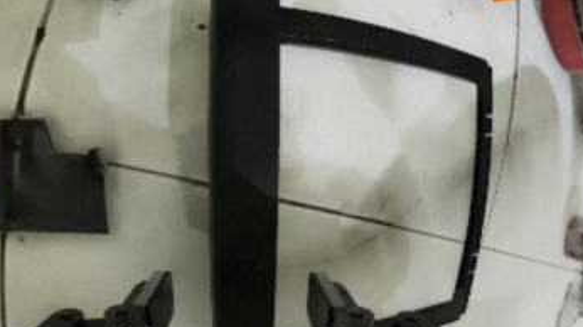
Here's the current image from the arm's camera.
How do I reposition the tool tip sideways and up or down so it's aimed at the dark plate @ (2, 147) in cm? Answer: 14.2 centimetres to the left and 7.0 centimetres up.
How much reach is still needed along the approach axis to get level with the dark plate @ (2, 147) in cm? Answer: About 3.1 centimetres.
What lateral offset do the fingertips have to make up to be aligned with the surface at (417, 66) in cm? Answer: 13.3 centimetres to the right.
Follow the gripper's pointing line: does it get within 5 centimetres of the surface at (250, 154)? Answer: No.
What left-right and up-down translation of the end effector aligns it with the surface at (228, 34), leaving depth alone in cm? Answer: 0.5 centimetres to the left and 11.4 centimetres up.
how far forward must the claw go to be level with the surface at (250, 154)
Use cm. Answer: About 1.2 centimetres.
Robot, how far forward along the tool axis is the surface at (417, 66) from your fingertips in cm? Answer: About 10.1 centimetres.
